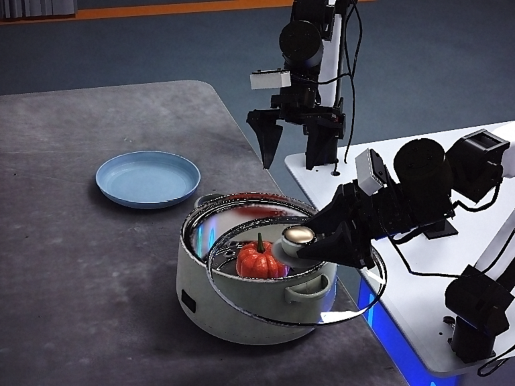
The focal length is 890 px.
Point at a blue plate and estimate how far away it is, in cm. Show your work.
Location: (167, 185)
Edge pixels: (96, 179), (199, 179)
Apparent size = 199 - 96 = 103 px
Physical size ≈ 19.5 cm
Distance from the camera = focal length · physical size / apparent size = 890 · 19.5 / 103 = 168.5 cm
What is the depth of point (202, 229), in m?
1.392
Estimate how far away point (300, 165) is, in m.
1.795
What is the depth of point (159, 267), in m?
1.483
